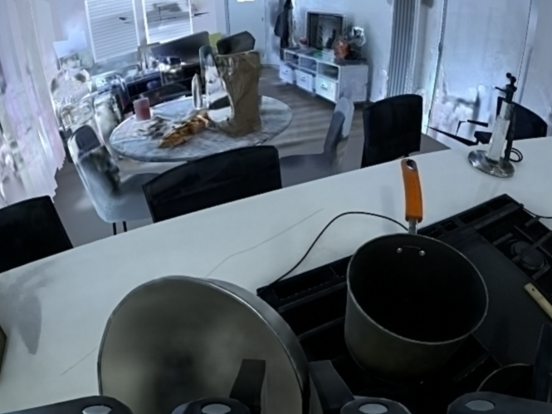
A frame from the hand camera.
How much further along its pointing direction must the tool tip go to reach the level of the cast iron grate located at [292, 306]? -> 44.6 cm.
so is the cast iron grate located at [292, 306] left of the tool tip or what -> Nope.
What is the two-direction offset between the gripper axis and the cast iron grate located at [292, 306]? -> Right: 2.5 cm, down: 3.2 cm.
